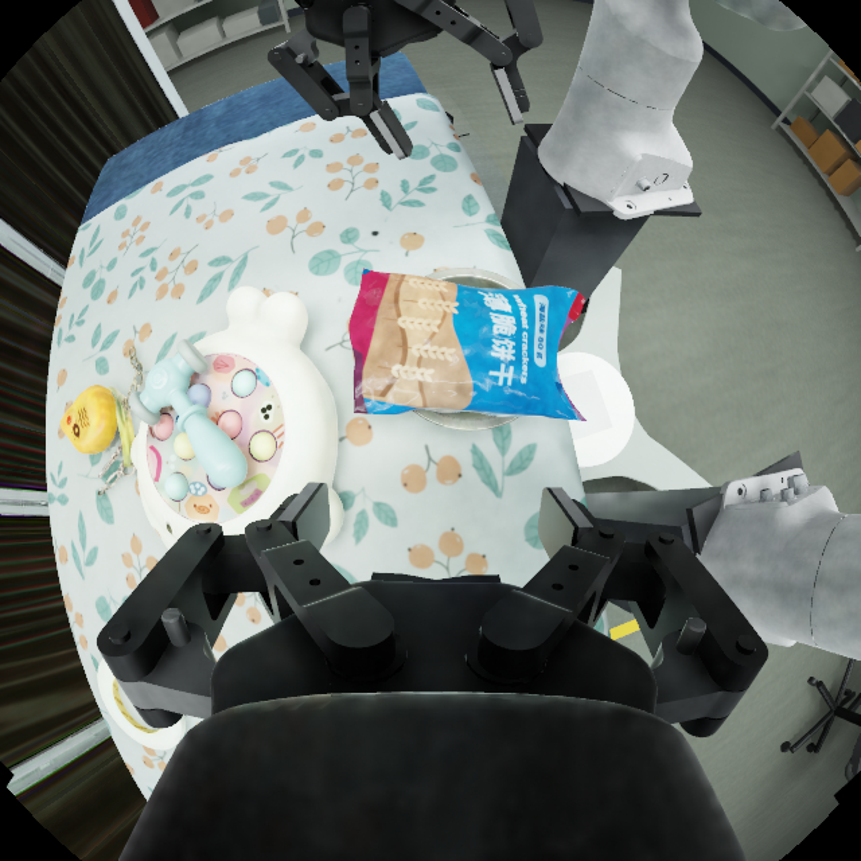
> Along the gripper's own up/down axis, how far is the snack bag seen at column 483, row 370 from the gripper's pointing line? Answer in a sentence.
Go 4.5 cm up.
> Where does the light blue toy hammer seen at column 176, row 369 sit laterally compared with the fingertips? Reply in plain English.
20.1 cm left to line up with the light blue toy hammer seen at column 176, row 369.
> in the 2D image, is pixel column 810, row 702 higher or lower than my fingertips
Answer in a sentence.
In the 2D image, pixel column 810, row 702 appears lower than the fingertips.
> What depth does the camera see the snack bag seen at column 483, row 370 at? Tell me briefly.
About 24.4 cm.
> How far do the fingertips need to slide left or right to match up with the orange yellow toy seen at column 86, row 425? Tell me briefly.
Just about 36.4 cm left.
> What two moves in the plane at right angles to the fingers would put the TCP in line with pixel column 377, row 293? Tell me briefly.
Just 4.3 cm left and 10.0 cm up.
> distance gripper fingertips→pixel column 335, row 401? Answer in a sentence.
I estimate 19.8 cm.
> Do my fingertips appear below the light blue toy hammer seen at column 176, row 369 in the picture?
Yes.
